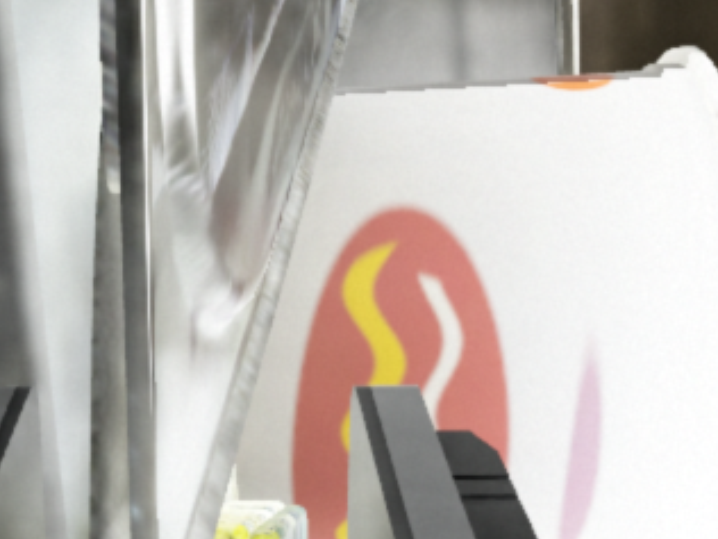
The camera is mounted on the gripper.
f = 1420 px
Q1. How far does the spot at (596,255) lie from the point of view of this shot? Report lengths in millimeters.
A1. 339

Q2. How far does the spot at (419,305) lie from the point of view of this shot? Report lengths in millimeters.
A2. 338

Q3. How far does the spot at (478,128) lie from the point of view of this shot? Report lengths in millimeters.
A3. 360

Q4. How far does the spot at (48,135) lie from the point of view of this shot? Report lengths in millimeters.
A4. 179

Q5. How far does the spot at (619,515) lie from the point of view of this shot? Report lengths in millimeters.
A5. 352

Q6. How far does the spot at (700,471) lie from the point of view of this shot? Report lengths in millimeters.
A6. 344

